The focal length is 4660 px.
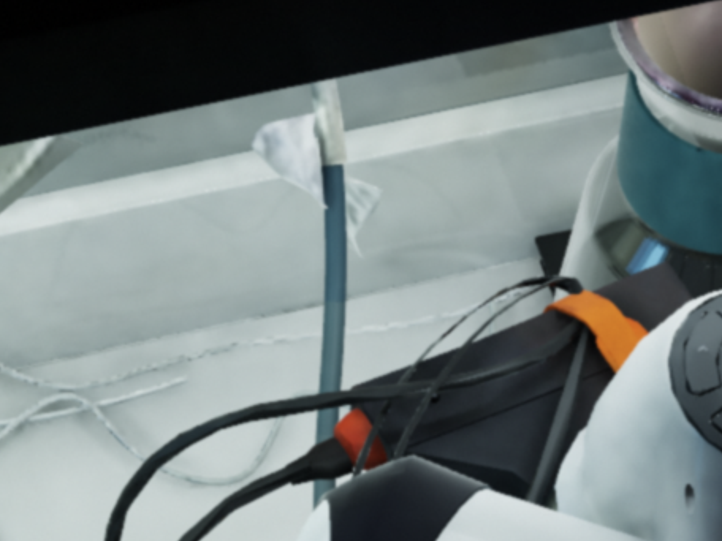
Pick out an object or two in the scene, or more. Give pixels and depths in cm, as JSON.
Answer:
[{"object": "dark teal cable", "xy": [344, 222], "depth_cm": 179.2}]

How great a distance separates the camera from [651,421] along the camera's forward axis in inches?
59.08

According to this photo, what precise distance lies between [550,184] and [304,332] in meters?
0.126

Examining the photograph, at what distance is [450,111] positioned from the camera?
6.573ft

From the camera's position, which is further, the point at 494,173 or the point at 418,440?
the point at 494,173

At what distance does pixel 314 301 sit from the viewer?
2.062m

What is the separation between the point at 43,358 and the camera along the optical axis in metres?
2.036

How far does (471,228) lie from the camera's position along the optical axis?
2.052 meters

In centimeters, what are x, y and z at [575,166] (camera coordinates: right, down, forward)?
(9.4, -4.5, 203.7)

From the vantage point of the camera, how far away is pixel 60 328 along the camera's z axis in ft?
6.632

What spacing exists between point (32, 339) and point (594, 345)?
1.346ft

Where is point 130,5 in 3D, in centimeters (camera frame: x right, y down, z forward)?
(-6.5, -7.5, 131.6)

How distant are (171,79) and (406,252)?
0.714 metres

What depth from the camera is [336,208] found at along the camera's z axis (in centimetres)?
179.0

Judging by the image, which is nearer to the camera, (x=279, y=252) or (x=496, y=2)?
(x=496, y=2)

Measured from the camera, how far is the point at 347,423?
1662 mm

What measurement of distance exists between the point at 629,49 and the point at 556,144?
0.579 ft

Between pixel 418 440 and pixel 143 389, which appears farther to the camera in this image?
pixel 143 389
